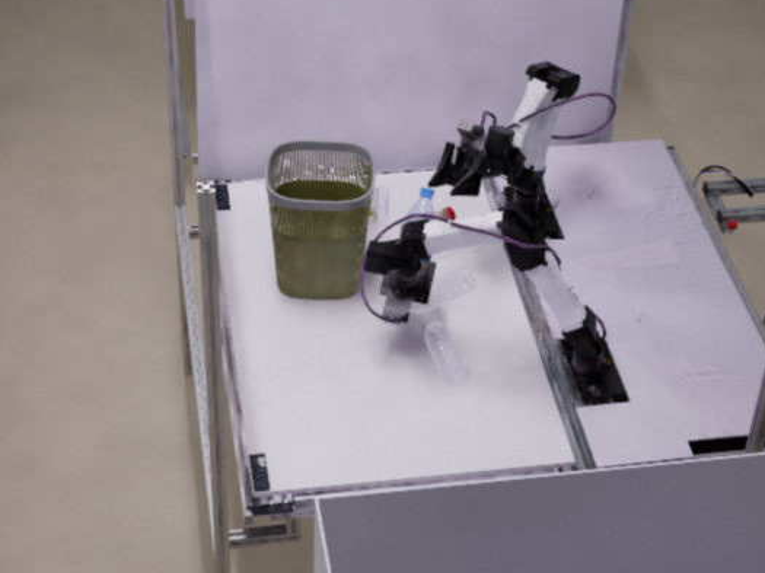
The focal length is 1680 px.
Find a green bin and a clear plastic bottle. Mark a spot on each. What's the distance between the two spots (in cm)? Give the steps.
Green bin: at (306, 248), depth ≈ 389.6 cm
Clear plastic bottle: at (450, 356), depth ≈ 379.7 cm
Difference across the image ≈ 41.8 cm
Depth difference = 389.6 - 379.7 = 9.9 cm
Total distance = √(difference across the image² + depth difference²) = √(41.8² + 9.9²) = 43.0 cm
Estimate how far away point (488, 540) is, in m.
2.356
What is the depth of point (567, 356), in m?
3.884
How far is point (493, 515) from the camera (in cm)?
232.3
